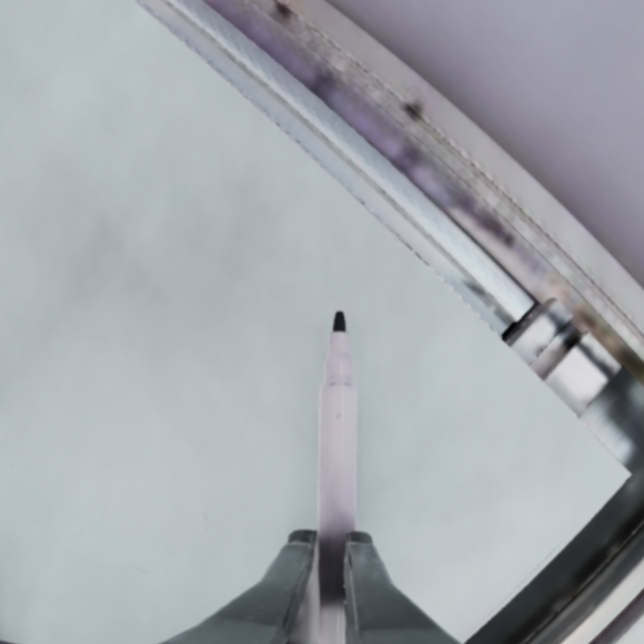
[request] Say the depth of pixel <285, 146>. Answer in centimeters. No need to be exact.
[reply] 21 centimeters
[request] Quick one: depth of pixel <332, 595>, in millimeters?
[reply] 131 millimeters
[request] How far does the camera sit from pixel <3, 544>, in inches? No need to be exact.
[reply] 8 inches
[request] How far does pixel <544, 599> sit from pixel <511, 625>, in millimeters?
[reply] 17 millimeters
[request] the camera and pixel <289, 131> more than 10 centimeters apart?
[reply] Yep
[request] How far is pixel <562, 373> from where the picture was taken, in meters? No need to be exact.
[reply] 0.21 meters
